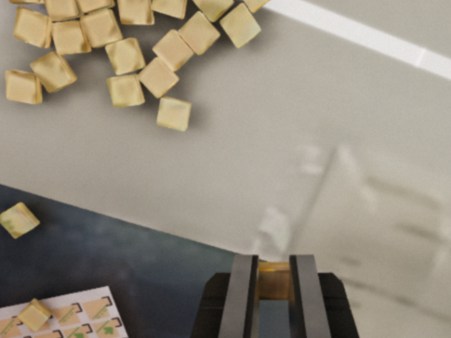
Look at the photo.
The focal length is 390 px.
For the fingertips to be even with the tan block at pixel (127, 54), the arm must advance 55 mm.
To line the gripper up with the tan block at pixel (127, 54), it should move 51 mm left and 61 mm up.
